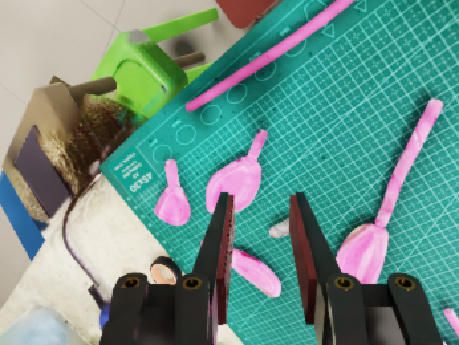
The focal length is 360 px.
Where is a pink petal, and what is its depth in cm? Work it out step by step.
Pixel: (234, 175)
Opposite edges: (229, 163), (257, 191)
Size in the image = √((257 − 229)² + (191 − 163)²) = 40 px
Actual size ≈ 2.9 cm
Depth = focal length × actual size ÷ size in the image = 360 × 2.9 ÷ 40 = 26.1 cm
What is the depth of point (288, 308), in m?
0.30
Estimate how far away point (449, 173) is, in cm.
21.9
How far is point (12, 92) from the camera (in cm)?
133.8
